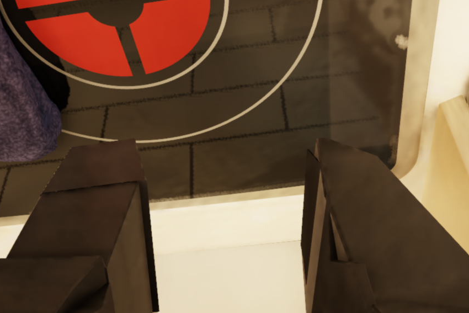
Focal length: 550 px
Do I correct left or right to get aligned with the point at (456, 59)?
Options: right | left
right
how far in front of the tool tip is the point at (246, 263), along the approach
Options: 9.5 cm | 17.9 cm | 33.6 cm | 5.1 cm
9.5 cm
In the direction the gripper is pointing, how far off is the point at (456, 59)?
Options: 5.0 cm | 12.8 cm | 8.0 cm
8.0 cm
